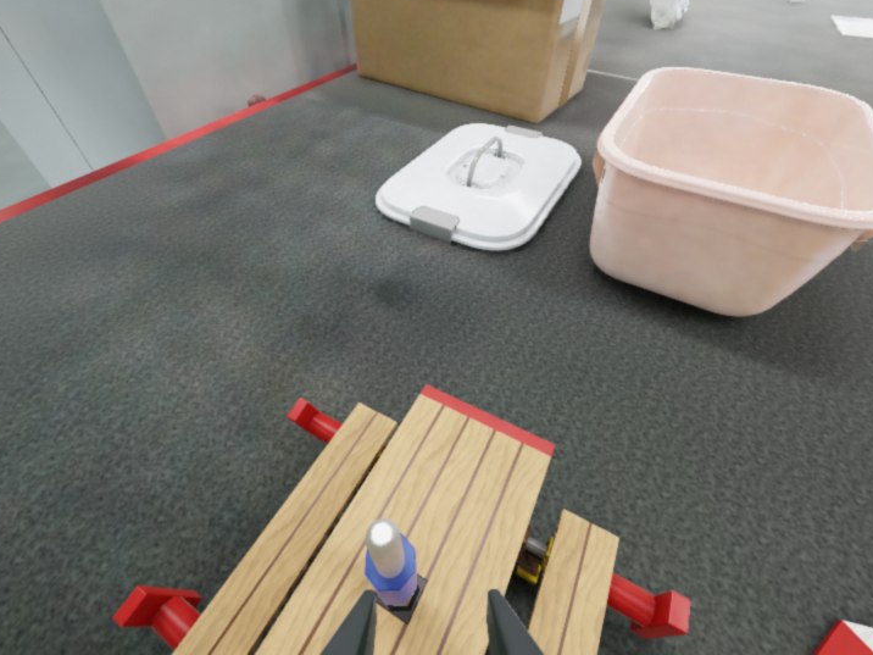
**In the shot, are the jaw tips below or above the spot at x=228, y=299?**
below

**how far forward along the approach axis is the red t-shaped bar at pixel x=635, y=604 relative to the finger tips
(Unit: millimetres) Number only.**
79

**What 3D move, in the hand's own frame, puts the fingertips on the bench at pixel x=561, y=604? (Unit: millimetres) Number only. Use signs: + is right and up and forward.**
65, -97, 74

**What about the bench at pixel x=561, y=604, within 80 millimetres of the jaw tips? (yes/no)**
no

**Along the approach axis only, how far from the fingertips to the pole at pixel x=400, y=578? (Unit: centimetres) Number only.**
1.7

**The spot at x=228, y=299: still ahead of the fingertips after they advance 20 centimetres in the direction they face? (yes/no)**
yes

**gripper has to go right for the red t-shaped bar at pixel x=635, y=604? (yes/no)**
yes

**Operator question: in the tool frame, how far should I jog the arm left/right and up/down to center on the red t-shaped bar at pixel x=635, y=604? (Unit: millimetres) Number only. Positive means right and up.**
104, -102

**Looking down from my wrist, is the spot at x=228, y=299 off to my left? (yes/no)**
yes

